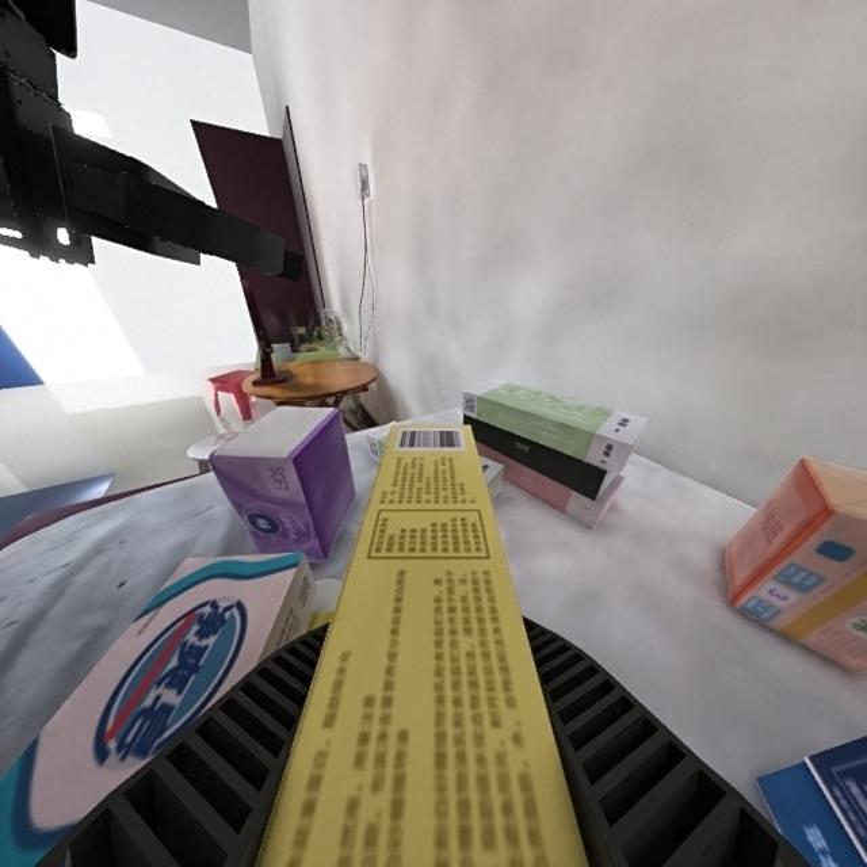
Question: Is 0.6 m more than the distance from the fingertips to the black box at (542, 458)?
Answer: Yep.

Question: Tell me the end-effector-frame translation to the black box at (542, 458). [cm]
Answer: 12.3 cm right, 1.2 cm up, 21.8 cm forward.

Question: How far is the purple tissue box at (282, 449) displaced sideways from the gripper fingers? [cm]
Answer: 11.0 cm left.

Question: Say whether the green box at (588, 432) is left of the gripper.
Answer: Nope.

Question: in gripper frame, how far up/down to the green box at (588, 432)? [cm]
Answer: 4.5 cm up.

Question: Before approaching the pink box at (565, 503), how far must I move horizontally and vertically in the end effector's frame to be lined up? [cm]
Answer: 14.7 cm right, 3.7 cm down.

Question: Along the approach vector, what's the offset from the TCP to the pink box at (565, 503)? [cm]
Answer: ~21.1 cm.

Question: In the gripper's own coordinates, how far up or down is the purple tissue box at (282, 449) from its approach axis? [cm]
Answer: 3.7 cm up.

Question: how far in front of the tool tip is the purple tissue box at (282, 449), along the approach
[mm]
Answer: ~123 mm.

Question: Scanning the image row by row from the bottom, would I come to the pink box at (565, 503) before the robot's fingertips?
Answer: Nope.

